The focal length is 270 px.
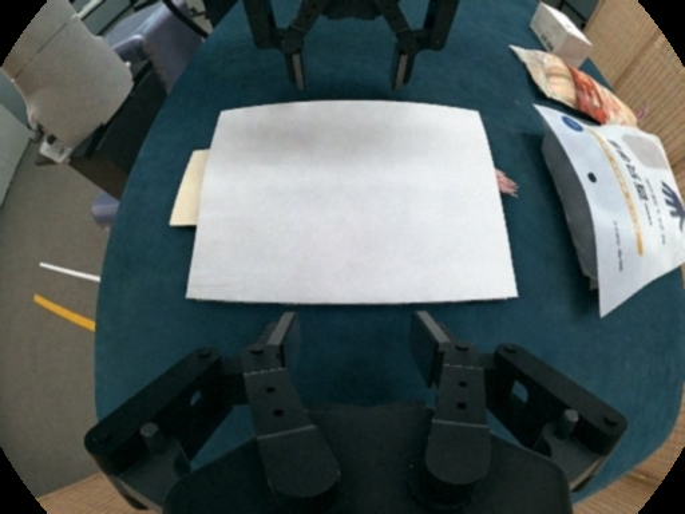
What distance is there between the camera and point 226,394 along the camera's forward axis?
0.080 m

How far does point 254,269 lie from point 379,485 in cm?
13.5

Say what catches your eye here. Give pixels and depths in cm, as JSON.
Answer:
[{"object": "small white box", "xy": [557, 44], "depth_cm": 22.9}, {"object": "notebook", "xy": [394, 200], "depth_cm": 16.5}]

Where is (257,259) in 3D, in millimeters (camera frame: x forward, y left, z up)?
(156, 51, -1)

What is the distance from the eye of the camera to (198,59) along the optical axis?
0.784 feet

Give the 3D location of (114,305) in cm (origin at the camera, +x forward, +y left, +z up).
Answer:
(16.1, 18.5, -4.0)

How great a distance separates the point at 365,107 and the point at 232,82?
15.3 cm

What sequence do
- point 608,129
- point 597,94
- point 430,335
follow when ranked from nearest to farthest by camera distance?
point 430,335 → point 608,129 → point 597,94

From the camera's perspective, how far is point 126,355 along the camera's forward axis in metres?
0.151

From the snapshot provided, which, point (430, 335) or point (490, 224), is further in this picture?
point (490, 224)

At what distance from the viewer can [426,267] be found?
154mm

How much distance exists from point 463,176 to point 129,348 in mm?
278

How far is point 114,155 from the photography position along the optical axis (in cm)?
23.8

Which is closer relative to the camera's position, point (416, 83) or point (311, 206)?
point (311, 206)

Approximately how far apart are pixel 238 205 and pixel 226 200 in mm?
10

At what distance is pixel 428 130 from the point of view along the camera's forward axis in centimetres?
17.5

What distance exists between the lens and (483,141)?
0.174 metres

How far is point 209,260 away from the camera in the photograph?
0.513 feet
